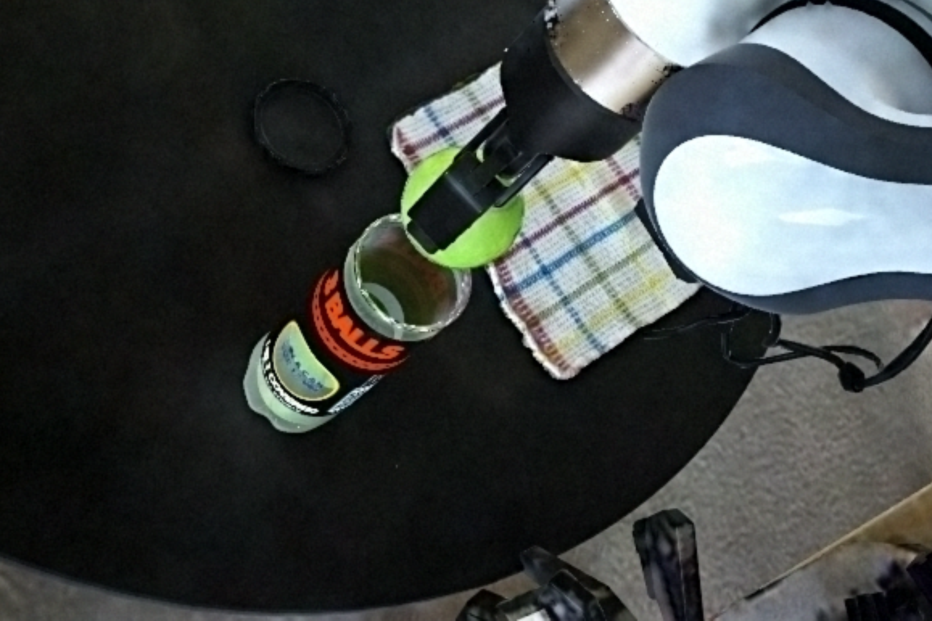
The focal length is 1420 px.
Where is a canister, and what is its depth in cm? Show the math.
Location: (338, 327)
Edge pixels: (309, 290), (392, 368)
Span in the image = sqrt((392 - 309)^2 + (368 - 290)^2) = 114 px
Physical span ≈ 7.2 cm
Distance = focal length * physical span / span in the image = 1420 * 7.2 / 114 = 89.7 cm
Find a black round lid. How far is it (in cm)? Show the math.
Location: (309, 134)
Edge pixels: (264, 88), (339, 164)
Span in the image = sqrt((339 - 264)^2 + (164 - 88)^2) = 107 px
Physical span ≈ 8.2 cm
Distance = focal length * physical span / span in the image = 1420 * 8.2 / 107 = 108.8 cm
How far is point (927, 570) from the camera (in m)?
1.02
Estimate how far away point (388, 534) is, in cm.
99.3
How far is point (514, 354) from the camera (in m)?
1.11
